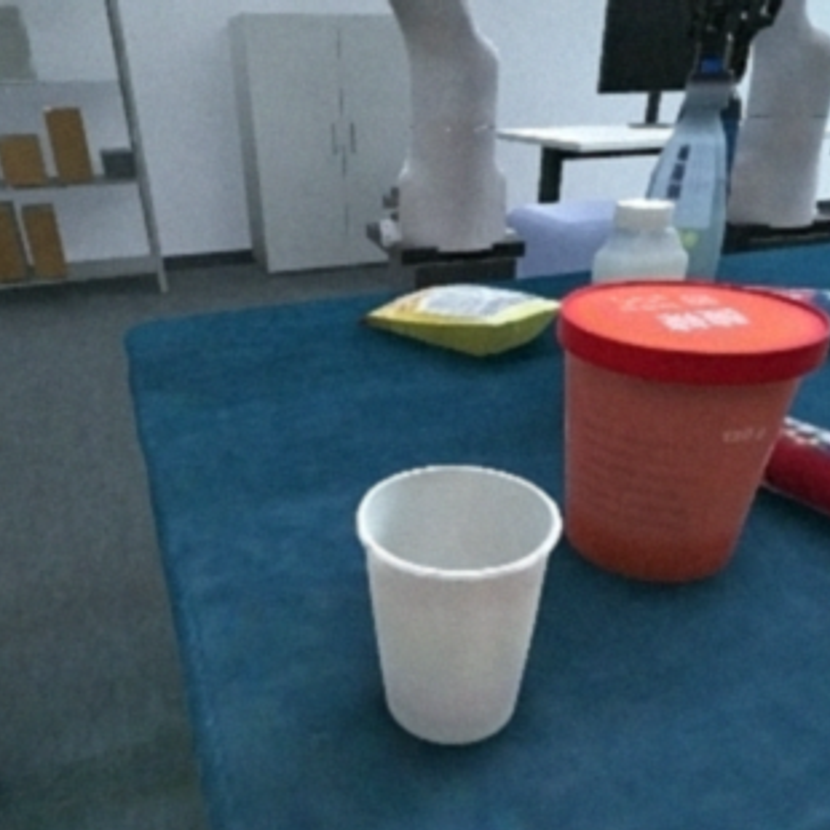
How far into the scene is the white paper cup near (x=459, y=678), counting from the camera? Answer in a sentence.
From the look of it, the white paper cup near (x=459, y=678) is 25.5 cm from the camera.
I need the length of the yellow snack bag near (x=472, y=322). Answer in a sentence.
End to end, the yellow snack bag near (x=472, y=322) spans about 18.6 cm.
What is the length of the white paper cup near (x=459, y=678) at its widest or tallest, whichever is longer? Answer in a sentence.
Based on the photo, the length of the white paper cup near (x=459, y=678) is estimated at 10.2 cm.
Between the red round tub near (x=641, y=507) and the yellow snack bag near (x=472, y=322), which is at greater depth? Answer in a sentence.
Of the red round tub near (x=641, y=507) and the yellow snack bag near (x=472, y=322), the more remote from the camera is the yellow snack bag.
